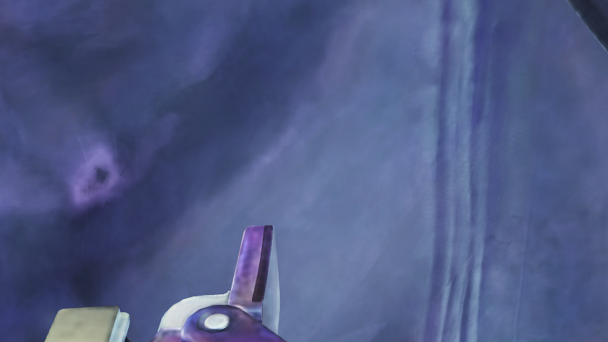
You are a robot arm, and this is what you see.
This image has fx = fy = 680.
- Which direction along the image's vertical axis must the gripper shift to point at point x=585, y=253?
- down
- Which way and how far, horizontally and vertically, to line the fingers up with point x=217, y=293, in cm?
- 6.9 cm left and 5.1 cm down
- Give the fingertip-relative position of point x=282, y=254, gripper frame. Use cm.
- 4.6 cm left, 3.9 cm down and 6.5 cm forward
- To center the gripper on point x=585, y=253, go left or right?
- right
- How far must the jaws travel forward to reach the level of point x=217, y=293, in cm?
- ~5.8 cm
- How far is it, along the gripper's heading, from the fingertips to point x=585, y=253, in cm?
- ~7.6 cm
